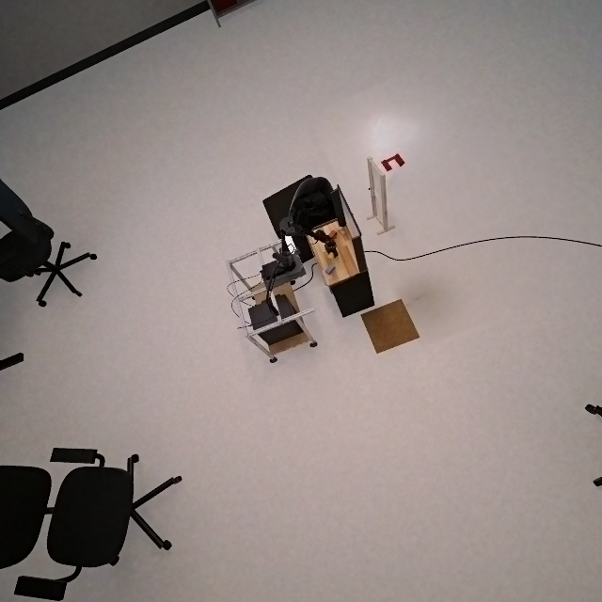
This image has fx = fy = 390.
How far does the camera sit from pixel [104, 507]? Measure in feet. 7.0
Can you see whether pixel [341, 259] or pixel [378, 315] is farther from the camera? pixel [378, 315]
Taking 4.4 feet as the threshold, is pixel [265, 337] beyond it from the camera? Yes
